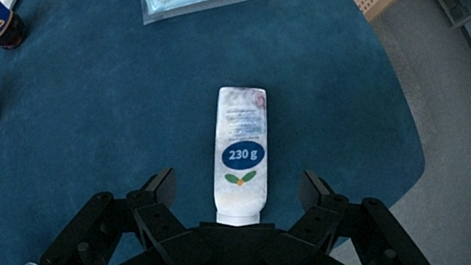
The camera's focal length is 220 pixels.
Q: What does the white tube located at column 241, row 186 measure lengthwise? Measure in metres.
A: Approx. 0.114 metres.
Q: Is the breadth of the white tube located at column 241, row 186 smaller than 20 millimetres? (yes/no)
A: No.
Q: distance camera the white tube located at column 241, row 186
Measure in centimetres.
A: Approx. 18.5 centimetres.
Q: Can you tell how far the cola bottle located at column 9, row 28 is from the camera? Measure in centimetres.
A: Approx. 18.2 centimetres.
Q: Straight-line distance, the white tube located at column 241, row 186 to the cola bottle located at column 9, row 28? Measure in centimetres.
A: Approx. 40.2 centimetres.
